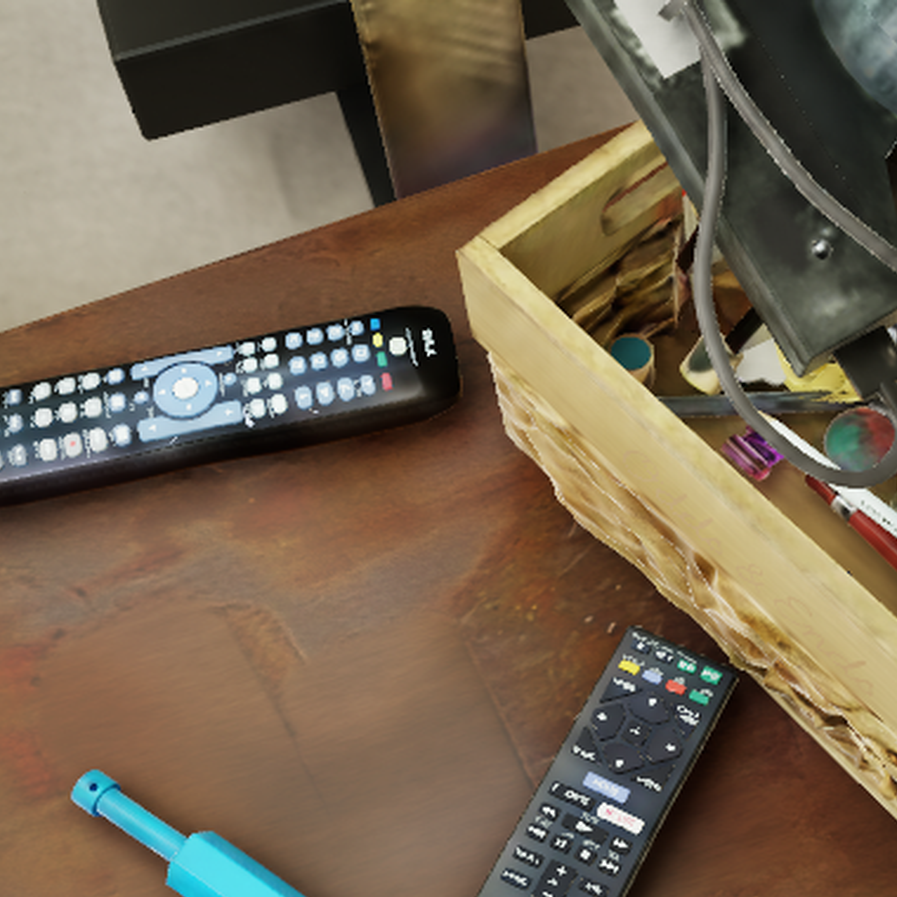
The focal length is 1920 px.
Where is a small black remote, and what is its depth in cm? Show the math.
Pixel: (577, 865)
Endpoints: (545, 773), (658, 831)
Apparent size = √((658 - 545)² + (831 - 773)²) = 127 px
True size ≈ 4.5 cm
Depth = focal length · true size / apparent size = 1920 · 4.5 / 127 = 68.0 cm
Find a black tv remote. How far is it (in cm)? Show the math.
Pixel: (135, 414)
Endpoints: (193, 349), (216, 464)
Apparent size = √((216 - 193)² + (464 - 349)²) = 117 px
True size ≈ 4.7 cm
Depth = focal length · true size / apparent size = 1920 · 4.7 / 117 = 77.1 cm
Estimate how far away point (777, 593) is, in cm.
63.2
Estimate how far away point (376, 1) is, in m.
0.859
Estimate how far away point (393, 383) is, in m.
0.754
